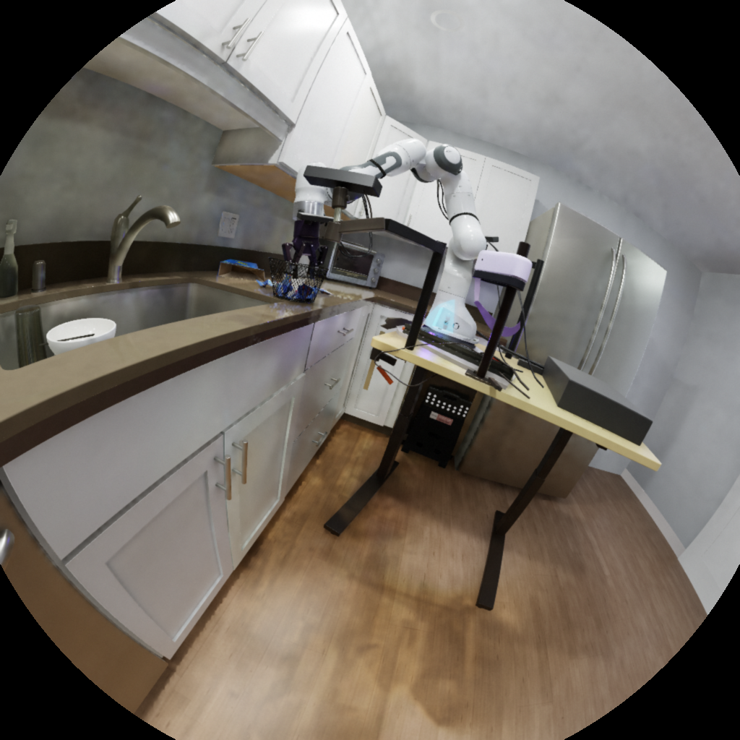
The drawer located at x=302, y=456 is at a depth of 119 cm.
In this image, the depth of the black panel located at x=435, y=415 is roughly 173 cm.
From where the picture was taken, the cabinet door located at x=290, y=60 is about 48 cm away.
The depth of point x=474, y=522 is 135 cm.
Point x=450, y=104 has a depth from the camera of 135 cm.
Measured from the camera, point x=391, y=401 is 184 cm away.
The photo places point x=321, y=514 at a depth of 120 cm.
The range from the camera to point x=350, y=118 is 98 cm.
